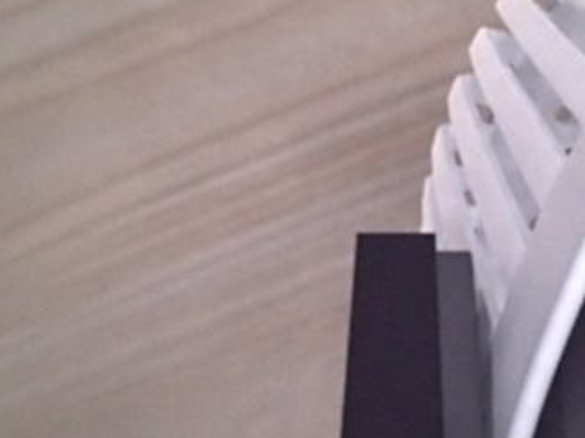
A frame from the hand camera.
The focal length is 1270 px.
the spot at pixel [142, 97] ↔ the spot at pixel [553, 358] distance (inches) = 6.8
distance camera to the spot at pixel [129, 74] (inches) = 9.8
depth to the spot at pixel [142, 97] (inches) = 9.8
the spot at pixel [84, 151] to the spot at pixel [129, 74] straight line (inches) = 0.7
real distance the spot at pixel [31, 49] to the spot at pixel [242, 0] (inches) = 1.6
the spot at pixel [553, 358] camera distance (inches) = 3.4
